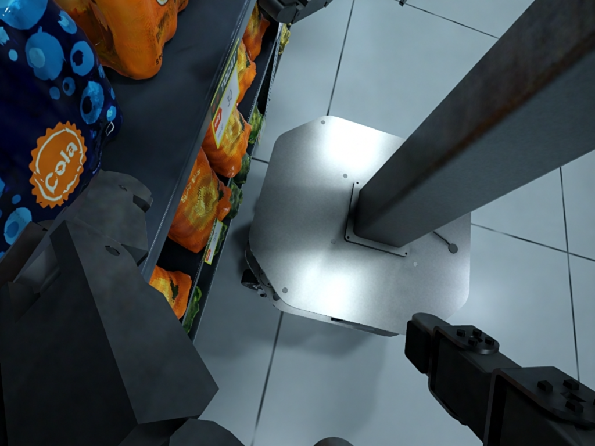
please estimate depth for pixel (244, 78)
Give it in cm. Return JSON.
Answer: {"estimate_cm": 83.8}
please estimate depth for pixel (202, 362)
Give it in cm. Return JSON.
Answer: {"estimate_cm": 7.1}
please estimate depth for pixel (235, 154)
Give it in cm. Return JSON.
Answer: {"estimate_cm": 75.7}
please estimate depth for pixel (285, 125)
Give it in cm. Return JSON.
Answer: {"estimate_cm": 141.7}
